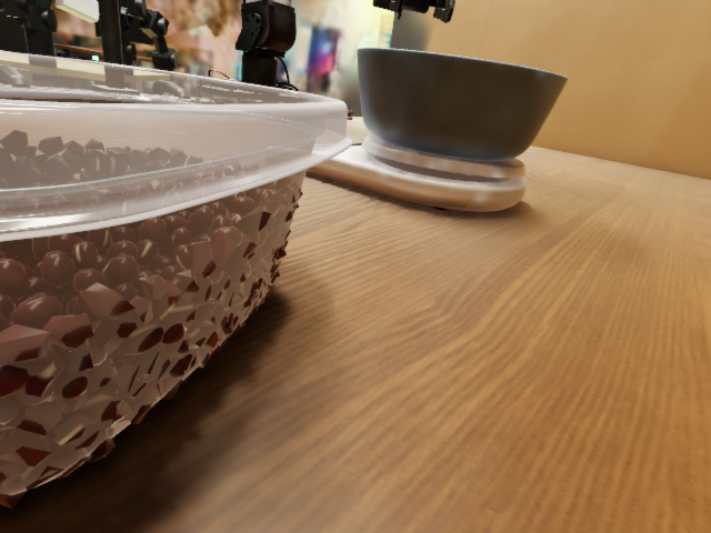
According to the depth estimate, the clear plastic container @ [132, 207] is 5.4 centimetres from the camera.
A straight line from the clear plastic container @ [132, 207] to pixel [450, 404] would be 10.3 centimetres long.
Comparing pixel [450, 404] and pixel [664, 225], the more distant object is pixel [664, 225].
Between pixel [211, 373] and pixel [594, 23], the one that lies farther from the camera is pixel [594, 23].
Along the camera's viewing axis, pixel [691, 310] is 21.7 centimetres out.
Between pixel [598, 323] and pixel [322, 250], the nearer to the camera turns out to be pixel [598, 323].
